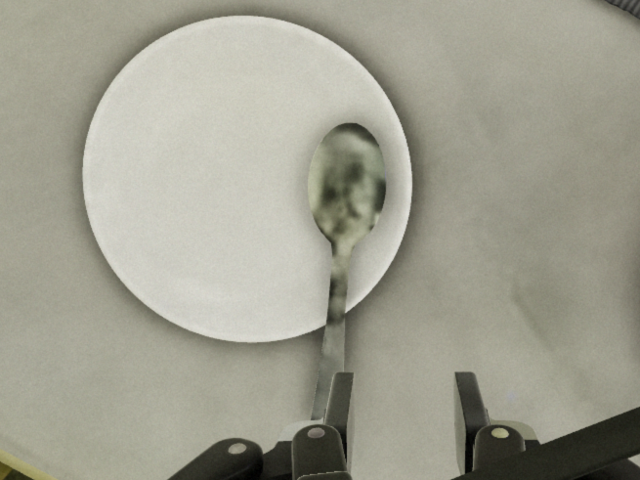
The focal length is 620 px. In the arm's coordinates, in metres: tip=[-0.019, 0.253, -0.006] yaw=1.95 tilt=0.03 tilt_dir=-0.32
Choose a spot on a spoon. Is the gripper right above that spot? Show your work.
Spoon: at (356, 165)
Going straight down, the gripper lands at: (403, 316)
Gap right in the image: about -0.021 m
Gap up in the image: about 0.070 m
Image right, in the arm's axes = (cos(yaw), sin(yaw)) = (cos(1.95), sin(1.95)) = (-0.370, 0.929)
Image up, in the arm's axes = (-sin(yaw), cos(yaw)) = (-0.929, -0.370)
Move = gap right * image right + gap up * image up = -0.021 * (-0.370, 0.929) + 0.070 * (-0.929, -0.370) = (-0.057, -0.045) m
Goal = tip + move = (-0.019, 0.253) + (-0.057, -0.045) = (-0.076, 0.208) m
Length of the move = sqrt((-0.057)^2 + (-0.045)^2) = 0.073 m
Lined up (within 0.02 m)? 0.073 >= 0.02, so no
